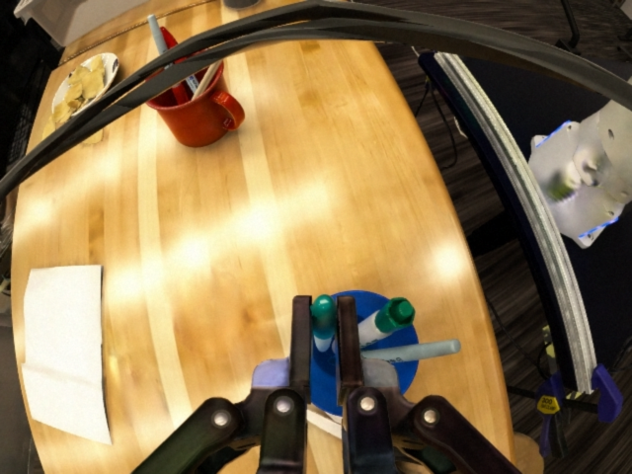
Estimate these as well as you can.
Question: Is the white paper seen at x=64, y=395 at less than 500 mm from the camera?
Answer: yep

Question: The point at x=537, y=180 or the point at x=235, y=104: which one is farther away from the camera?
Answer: the point at x=537, y=180

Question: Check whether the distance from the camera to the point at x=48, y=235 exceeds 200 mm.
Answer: yep

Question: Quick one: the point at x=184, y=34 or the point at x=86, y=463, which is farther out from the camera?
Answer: the point at x=184, y=34

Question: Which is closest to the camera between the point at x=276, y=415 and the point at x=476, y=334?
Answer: the point at x=276, y=415

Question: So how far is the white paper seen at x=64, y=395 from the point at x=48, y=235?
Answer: about 207 mm

